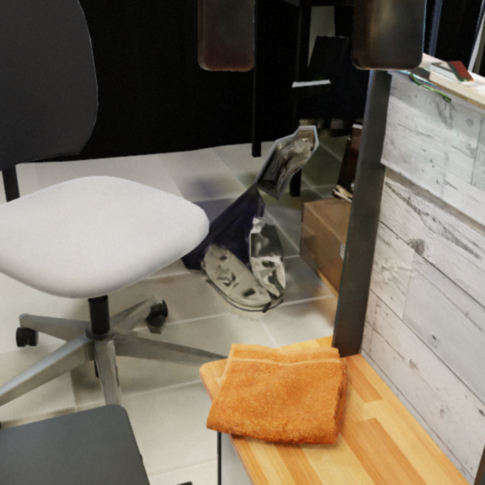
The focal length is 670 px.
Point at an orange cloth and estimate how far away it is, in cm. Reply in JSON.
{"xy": [310, 388], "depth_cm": 94.4}
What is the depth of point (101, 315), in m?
1.724
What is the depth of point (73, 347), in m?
1.723
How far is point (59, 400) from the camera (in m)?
1.788
